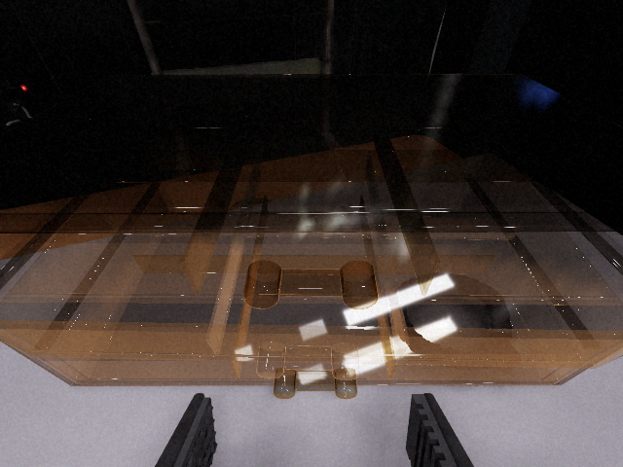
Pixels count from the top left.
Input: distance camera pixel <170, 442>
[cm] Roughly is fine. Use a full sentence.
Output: Pixel <170, 442> is at a depth of 8 centimeters.
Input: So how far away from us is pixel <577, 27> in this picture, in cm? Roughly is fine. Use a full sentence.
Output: Looking through the camera, pixel <577, 27> is about 88 centimeters away.
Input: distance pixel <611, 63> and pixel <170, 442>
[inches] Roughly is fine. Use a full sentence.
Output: Pixel <611, 63> and pixel <170, 442> sit about 50 inches from each other.
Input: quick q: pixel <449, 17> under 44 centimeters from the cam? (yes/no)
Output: No.
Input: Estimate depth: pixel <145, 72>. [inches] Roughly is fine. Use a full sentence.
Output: In camera coordinates, pixel <145, 72> has a depth of 62 inches.
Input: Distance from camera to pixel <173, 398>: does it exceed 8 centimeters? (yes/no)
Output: Yes.
